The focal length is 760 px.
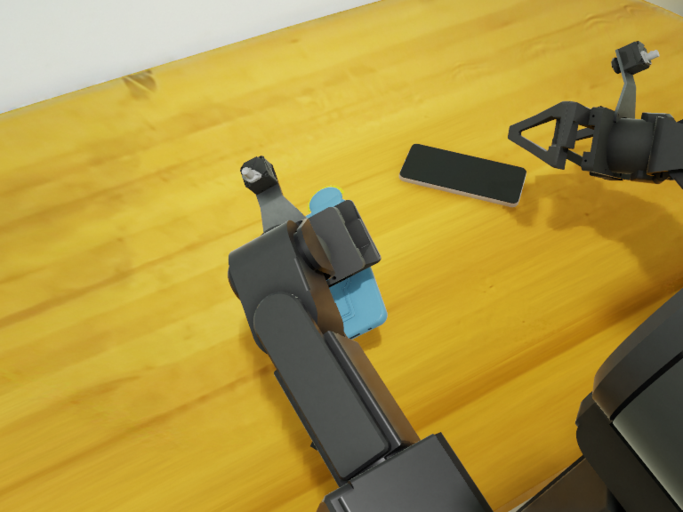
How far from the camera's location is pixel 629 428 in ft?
0.73

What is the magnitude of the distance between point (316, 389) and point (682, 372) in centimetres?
37.8

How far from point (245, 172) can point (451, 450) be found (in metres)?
0.31

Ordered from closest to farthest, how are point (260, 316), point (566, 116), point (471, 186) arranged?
1. point (260, 316)
2. point (566, 116)
3. point (471, 186)

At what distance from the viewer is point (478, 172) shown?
40.02 inches

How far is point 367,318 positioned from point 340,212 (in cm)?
10.9

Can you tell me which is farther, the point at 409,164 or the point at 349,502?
the point at 409,164

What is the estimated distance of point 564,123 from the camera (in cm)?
75.8

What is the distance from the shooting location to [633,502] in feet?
0.85

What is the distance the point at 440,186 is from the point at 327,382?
50.5cm

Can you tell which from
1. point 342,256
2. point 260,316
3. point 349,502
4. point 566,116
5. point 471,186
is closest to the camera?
point 349,502

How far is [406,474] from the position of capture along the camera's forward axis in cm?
51.6

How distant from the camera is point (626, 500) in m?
0.26

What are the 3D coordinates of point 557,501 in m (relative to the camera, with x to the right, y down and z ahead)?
(0.091, 0.104, 0.321)

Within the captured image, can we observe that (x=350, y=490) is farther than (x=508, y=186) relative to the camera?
No

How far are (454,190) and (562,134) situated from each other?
249 millimetres

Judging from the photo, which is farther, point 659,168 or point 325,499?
point 659,168

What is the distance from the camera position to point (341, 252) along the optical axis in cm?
70.3

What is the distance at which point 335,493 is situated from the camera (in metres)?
0.50

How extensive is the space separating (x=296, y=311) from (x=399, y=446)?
0.12 meters

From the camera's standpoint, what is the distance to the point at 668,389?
200 millimetres

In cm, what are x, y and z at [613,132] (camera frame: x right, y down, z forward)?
(27.7, -12.7, 77.2)

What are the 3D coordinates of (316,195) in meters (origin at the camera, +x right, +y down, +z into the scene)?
(-0.028, -0.068, 0.846)
